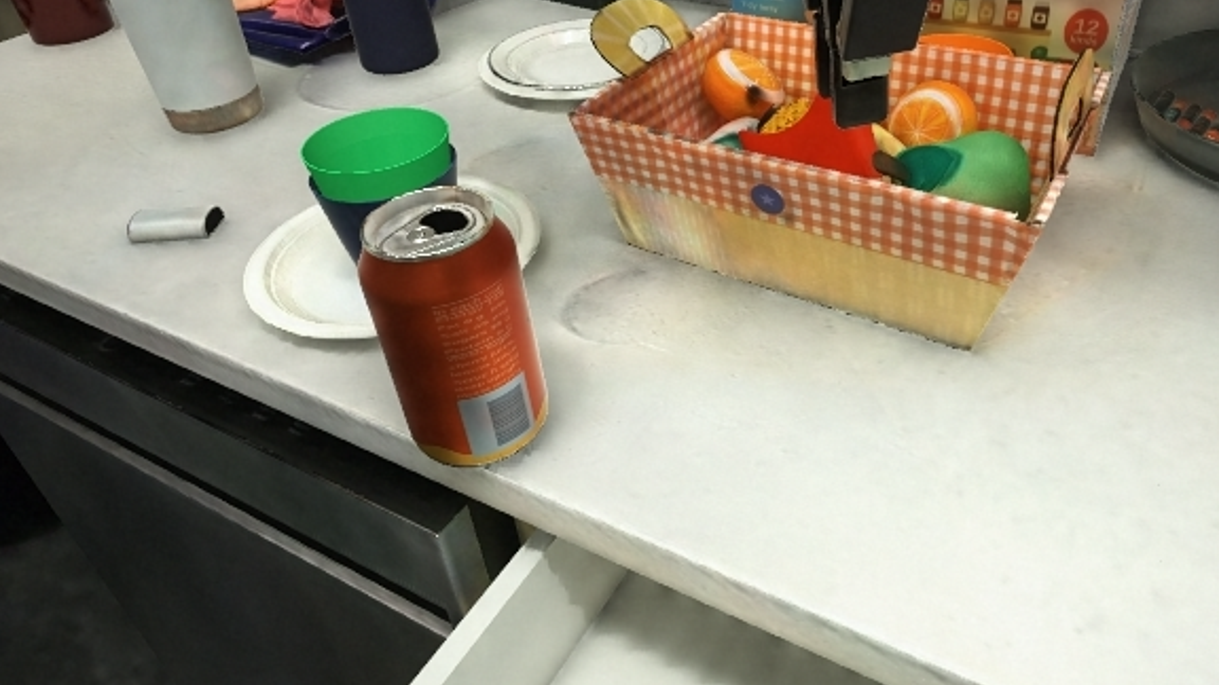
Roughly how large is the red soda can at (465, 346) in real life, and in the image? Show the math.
Actual size ≈ 12.9 cm
Opposite edges: (413, 190), (503, 460)
Apparent size = √((503 - 413)² + (460 - 190)²) = 285 px
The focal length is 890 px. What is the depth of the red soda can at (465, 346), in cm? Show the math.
Distance = focal length × actual size / apparent size = 890 × 12.9 / 285 = 40.3 cm
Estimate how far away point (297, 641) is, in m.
0.70
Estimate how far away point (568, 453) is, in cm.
42.2
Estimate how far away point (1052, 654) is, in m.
0.33
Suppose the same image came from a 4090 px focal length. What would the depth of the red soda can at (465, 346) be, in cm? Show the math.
Distance = focal length × actual size / apparent size = 4090 × 12.9 / 285 = 185.1 cm
